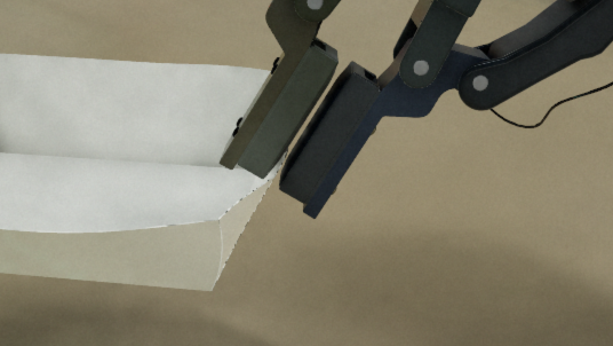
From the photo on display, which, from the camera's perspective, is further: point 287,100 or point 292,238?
point 292,238

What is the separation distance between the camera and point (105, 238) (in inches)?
8.94

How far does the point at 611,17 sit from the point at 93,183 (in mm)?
194

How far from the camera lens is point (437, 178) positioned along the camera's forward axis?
1.395ft

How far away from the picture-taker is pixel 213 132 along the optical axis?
1.031 feet

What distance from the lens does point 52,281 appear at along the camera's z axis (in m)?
0.36

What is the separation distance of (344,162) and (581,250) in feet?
0.57

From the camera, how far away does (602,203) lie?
404 mm

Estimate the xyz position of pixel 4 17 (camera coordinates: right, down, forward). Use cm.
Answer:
(-23.0, -11.8, 61.4)

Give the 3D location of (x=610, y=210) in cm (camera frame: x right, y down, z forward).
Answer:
(15.3, 1.9, 39.9)

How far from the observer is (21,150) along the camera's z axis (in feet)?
1.08

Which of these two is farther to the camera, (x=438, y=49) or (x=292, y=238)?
(x=292, y=238)

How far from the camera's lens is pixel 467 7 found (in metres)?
0.23

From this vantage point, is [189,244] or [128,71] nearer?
[189,244]

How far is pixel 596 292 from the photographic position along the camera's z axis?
348 mm

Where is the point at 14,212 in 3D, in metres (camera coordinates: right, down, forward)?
(-0.107, 0.014, 0.294)

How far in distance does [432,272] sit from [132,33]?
0.33m

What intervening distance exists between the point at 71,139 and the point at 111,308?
0.247 feet

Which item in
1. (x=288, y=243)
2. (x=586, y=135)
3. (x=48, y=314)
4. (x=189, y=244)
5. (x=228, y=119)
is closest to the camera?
(x=189, y=244)

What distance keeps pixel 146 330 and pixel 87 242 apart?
11.4 cm

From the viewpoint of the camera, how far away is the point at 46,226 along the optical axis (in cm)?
28.7

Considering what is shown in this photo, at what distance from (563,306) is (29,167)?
0.23 meters

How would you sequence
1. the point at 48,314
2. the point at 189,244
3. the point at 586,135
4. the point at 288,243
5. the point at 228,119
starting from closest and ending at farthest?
1. the point at 189,244
2. the point at 228,119
3. the point at 48,314
4. the point at 288,243
5. the point at 586,135
